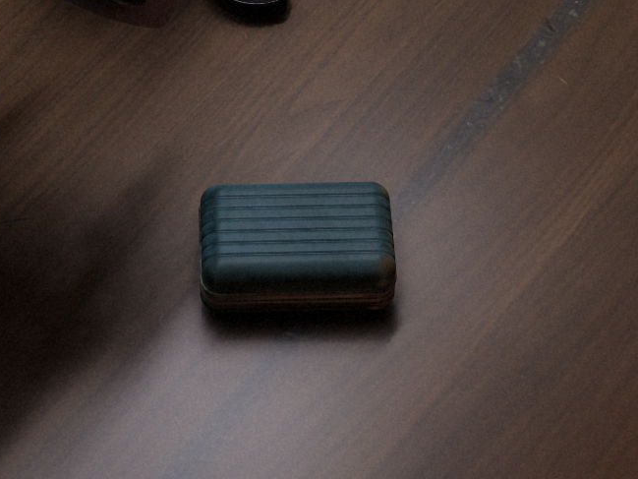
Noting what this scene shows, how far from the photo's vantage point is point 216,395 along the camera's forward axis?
1085mm

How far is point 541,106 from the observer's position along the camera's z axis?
122.6 centimetres

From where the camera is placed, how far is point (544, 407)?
1091 millimetres

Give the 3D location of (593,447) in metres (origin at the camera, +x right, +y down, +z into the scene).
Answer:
(0.164, 0.124, 1.077)

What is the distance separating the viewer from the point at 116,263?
1137 mm

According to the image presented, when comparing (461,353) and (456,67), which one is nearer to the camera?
(461,353)

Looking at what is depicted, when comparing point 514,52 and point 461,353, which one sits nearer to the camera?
point 461,353

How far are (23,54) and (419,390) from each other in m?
0.368

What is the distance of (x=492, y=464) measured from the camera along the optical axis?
1.067 meters

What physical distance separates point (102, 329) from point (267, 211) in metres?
0.124

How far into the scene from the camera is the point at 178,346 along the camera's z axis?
1104 millimetres

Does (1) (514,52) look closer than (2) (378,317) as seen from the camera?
No

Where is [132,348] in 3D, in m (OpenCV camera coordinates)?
(-0.114, 0.067, 1.102)

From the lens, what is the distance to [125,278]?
113.1cm

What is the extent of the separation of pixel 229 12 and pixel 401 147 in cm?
16.2

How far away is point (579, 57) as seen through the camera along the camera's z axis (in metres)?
1.252

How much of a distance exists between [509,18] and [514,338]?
26.6 cm
